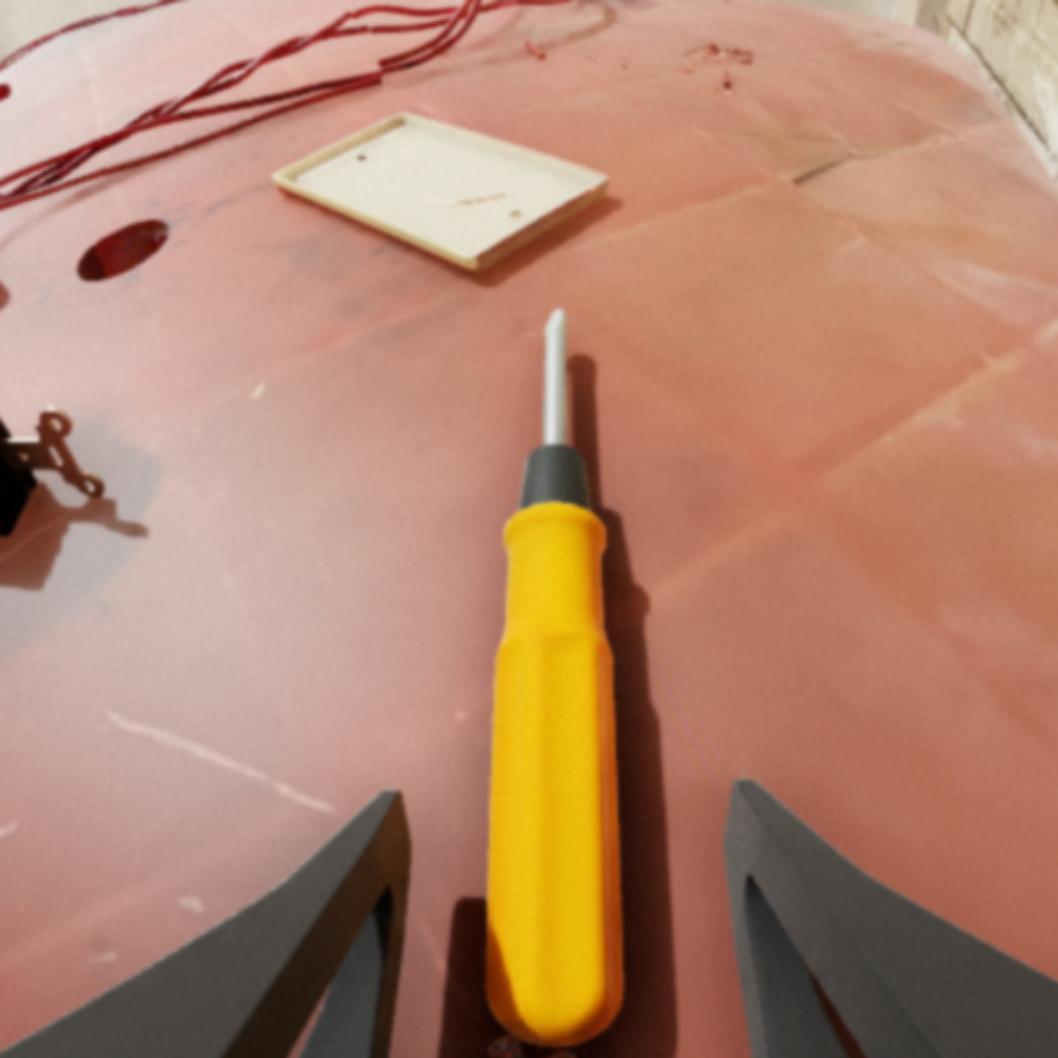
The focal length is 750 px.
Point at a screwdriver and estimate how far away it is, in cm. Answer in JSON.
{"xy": [534, 843], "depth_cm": 10.5}
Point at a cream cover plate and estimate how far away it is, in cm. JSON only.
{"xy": [406, 148], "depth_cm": 27.7}
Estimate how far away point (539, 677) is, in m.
0.122
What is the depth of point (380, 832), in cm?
9.2
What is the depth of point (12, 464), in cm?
16.2
